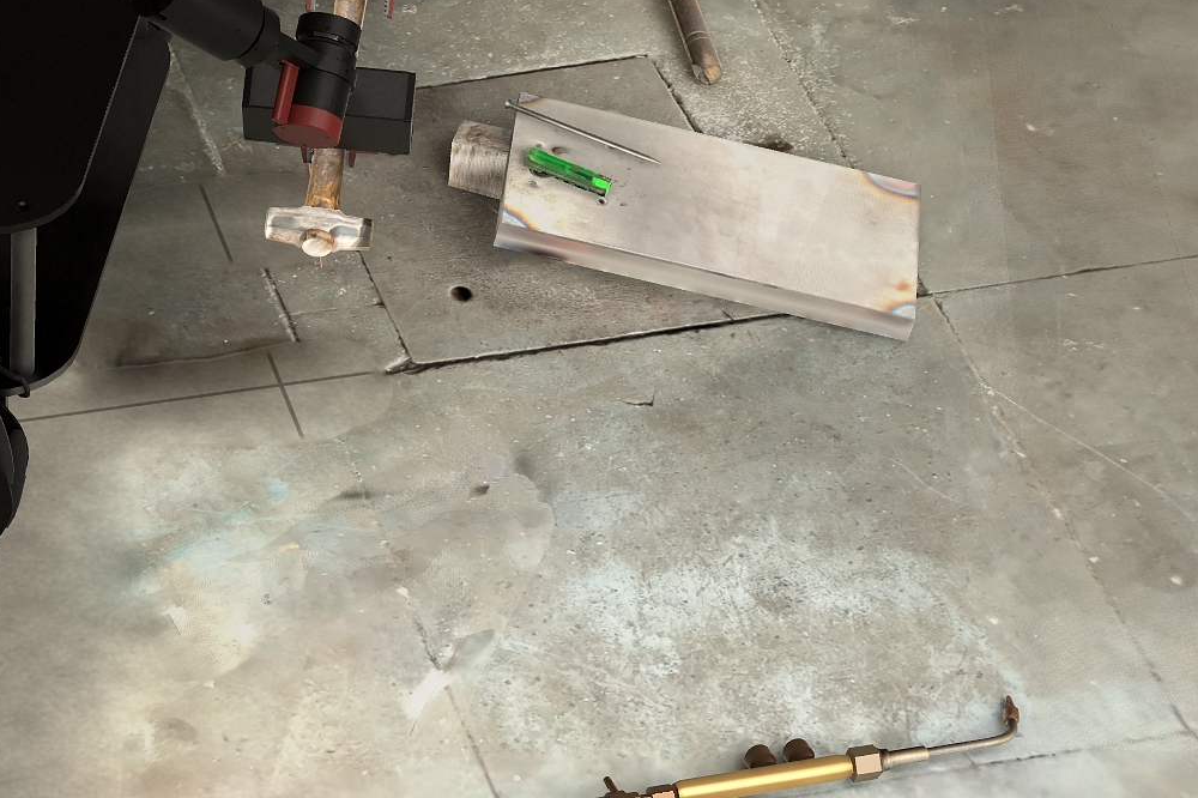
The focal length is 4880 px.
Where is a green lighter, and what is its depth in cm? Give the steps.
Position in the image: (540, 159)
Endpoints: (526, 155), (609, 188)
Apparent span = sqrt((609 - 526)**2 + (188 - 155)**2) = 89 px
Real span ~ 8.2 cm
Depth = focal length * real span / apparent span = 4880 * 8.2 / 89 = 449.6 cm
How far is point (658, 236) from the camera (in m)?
4.387
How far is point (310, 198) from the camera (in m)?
4.097
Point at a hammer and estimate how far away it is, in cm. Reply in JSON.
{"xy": [344, 230], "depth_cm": 406.4}
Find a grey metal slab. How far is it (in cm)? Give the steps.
Position in the image: (690, 218)
Endpoints: (505, 168), (917, 263)
Apparent span = sqrt((917 - 505)**2 + (263 - 168)**2) = 423 px
Real span ~ 38.5 cm
Depth = focal length * real span / apparent span = 4880 * 38.5 / 423 = 444.2 cm
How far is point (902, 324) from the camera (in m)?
4.376
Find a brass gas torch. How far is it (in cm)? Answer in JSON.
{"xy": [757, 778], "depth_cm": 390.4}
